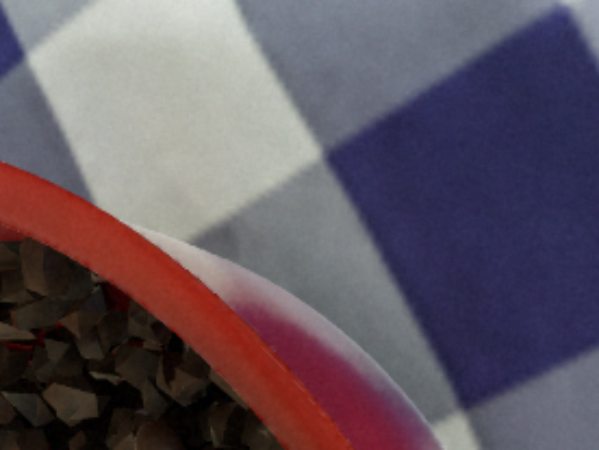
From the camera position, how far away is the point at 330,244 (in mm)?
186

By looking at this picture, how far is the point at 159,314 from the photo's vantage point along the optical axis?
0.131m

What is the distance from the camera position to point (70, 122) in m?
0.213

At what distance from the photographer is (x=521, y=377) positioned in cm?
17.2

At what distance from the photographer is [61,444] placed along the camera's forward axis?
217 mm

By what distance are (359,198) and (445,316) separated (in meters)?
0.021

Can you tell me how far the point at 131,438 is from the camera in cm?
20.0

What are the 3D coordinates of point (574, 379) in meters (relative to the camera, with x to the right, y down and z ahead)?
(0.037, 0.021, 0.167)

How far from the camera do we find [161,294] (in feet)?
0.424

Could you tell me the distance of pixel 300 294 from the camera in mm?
191

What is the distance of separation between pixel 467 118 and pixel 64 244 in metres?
0.060

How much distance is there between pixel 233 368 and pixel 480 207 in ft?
0.186

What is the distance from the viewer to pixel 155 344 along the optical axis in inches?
7.32

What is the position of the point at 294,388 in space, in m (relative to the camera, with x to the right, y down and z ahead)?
(0.000, 0.016, 0.123)

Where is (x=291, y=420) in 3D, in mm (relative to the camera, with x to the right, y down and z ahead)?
(-1, 19, 123)

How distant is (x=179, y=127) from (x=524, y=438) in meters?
0.071
